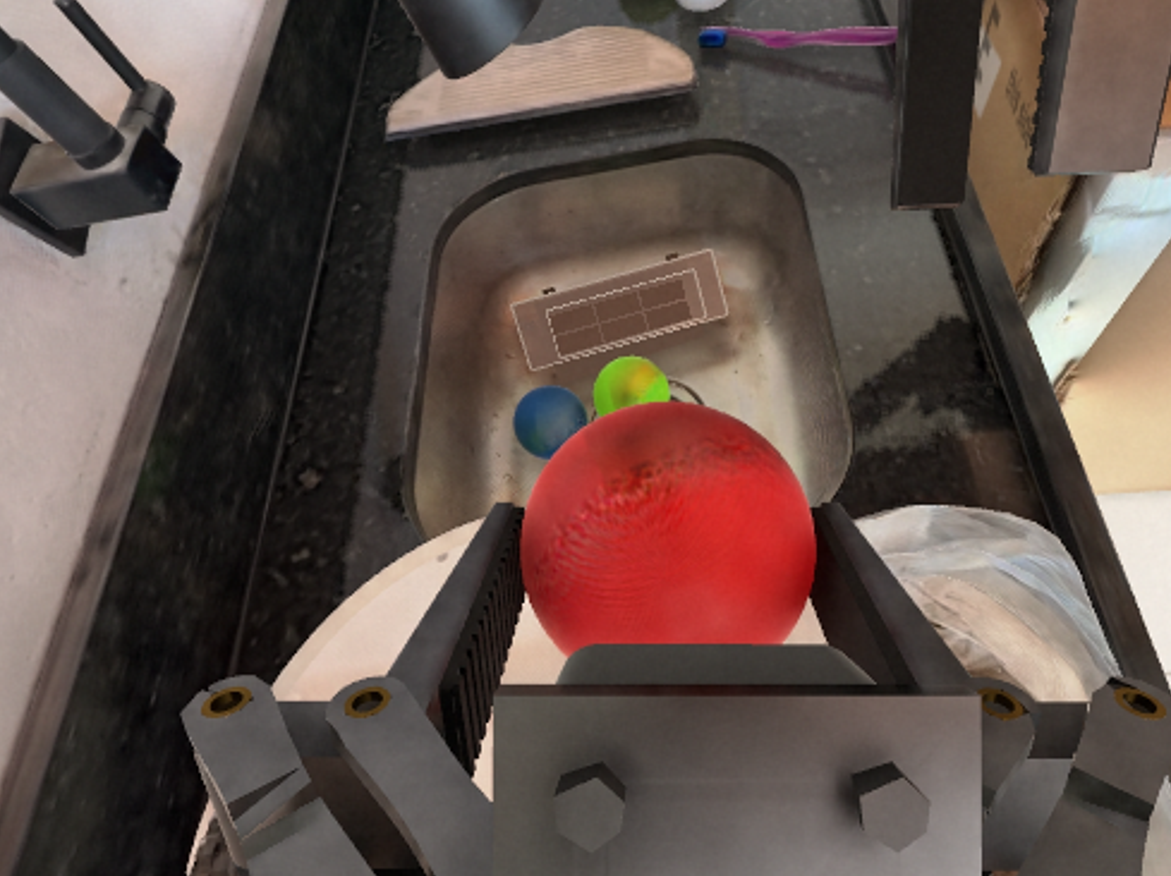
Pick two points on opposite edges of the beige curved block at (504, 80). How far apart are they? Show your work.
Real size ~ 27.8 cm
Endpoints: (397, 98), (684, 52)
Size in pixels = sqrt((684 - 397)**2 + (98 - 52)**2) = 291 px
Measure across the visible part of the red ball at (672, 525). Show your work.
Real size ~ 6.3 cm
Endpoints: (522, 535), (811, 516)
Size in pixels = sqrt((811 - 522)**2 + (535 - 516)**2) = 290 px
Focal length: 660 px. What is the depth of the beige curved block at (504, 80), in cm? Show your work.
Distance = focal length * real size / size in pixels = 660 * 27.8 / 291 = 63.1 cm
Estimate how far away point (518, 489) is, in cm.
63.2
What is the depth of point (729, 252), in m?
0.68
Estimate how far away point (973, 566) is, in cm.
33.4
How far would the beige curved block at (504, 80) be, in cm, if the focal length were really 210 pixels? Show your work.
Distance = focal length * real size / size in pixels = 210 * 27.8 / 291 = 20.1 cm
